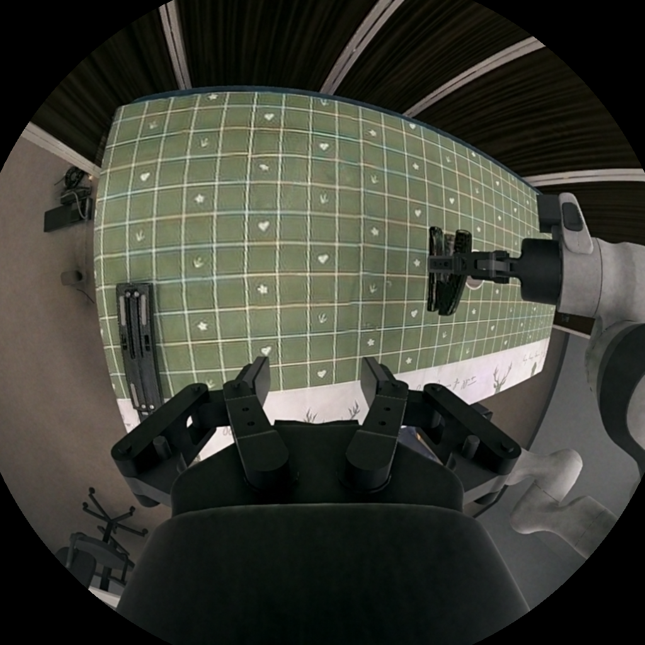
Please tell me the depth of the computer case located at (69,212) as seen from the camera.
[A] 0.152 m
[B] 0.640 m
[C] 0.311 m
B
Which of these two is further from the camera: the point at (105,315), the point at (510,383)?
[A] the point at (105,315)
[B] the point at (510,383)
B
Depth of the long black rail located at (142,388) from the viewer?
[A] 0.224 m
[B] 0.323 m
B
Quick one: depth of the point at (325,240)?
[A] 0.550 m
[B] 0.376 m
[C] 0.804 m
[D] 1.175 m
B
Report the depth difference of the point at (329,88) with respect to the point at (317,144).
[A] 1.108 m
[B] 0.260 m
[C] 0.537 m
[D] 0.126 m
B
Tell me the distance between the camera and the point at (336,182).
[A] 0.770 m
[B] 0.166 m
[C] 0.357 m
C
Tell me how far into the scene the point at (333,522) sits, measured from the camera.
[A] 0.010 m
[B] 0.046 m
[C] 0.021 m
C
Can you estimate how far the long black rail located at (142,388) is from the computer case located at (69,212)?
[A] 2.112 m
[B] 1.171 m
B
